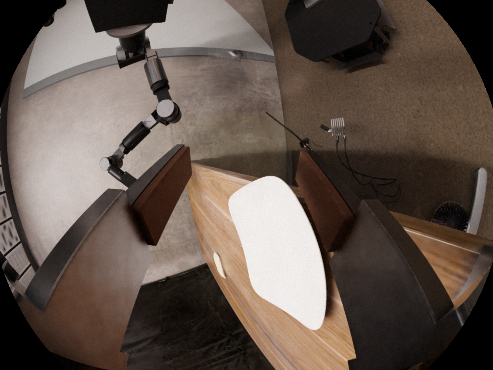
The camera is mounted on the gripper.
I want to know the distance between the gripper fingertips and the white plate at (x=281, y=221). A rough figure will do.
Roughly 15 cm
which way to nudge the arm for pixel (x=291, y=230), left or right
Right
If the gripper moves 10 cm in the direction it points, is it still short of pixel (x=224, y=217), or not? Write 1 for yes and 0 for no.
1
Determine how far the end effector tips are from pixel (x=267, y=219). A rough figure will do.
Roughly 18 cm
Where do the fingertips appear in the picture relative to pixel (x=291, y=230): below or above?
Above
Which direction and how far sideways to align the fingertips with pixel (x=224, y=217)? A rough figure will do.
Left 6 cm
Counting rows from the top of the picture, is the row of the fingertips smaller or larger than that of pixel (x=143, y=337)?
Smaller
